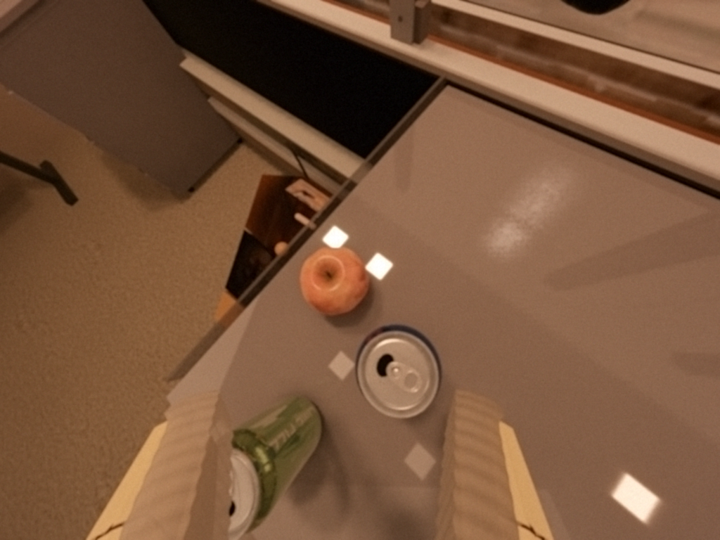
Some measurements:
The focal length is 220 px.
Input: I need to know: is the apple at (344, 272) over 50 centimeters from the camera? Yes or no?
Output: no
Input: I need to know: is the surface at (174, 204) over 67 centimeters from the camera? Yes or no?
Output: yes
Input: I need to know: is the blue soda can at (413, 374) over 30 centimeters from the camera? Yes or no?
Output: no
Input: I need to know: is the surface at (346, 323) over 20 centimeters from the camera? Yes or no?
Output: yes
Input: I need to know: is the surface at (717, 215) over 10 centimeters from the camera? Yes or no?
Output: yes
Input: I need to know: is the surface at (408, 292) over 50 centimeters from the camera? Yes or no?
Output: no
